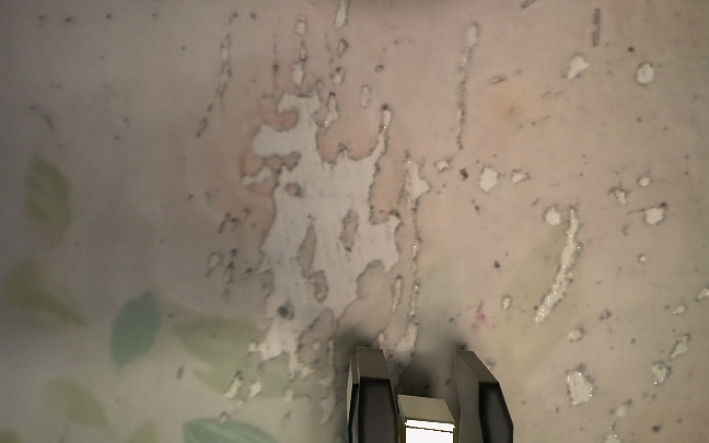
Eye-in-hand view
Prompt: Distance of the point at column 174, row 62 from the lens?
A: 0.176 m
B: 0.103 m
C: 0.061 m
Response: A

Prompt: Say the depth of the point at column 365, row 209.
A: 0.180 m
B: 0.320 m
C: 0.101 m
D: 0.570 m
Response: A

Prompt: I'd like the distance from the camera to the point at column 477, row 286.
A: 0.182 m
B: 1.653 m
C: 0.792 m
D: 0.380 m
Response: A

Prompt: Give me the depth of the point at column 597, row 433.
A: 0.097 m
B: 0.687 m
C: 0.357 m
D: 0.186 m
Response: D

Prompt: What's the range from the camera to the point at column 440, row 224?
A: 0.098 m
B: 0.053 m
C: 0.181 m
D: 0.334 m
Response: C

